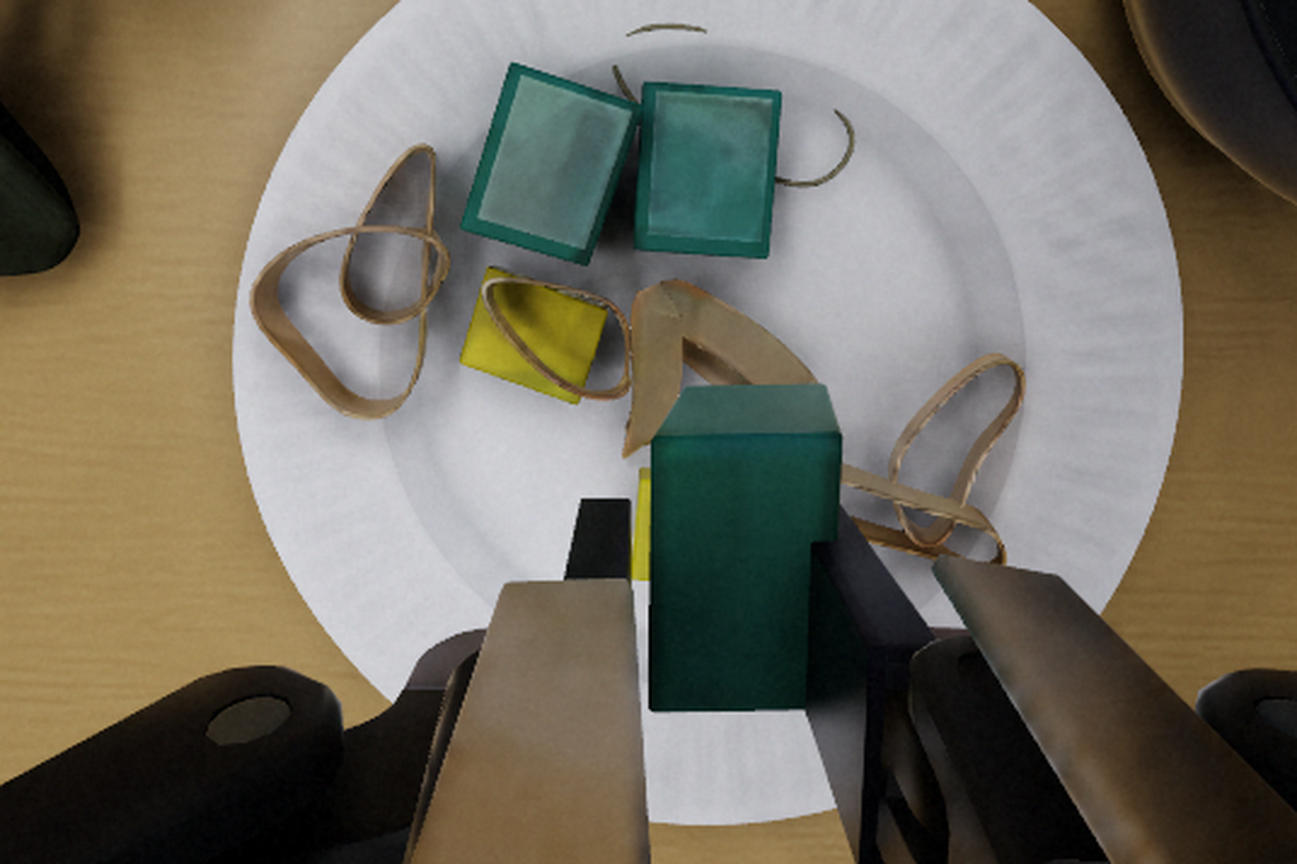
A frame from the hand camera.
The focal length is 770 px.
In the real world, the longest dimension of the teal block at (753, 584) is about 4.1 cm.
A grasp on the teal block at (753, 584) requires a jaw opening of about 1.9 cm.
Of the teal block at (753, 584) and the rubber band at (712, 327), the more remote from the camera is the rubber band.
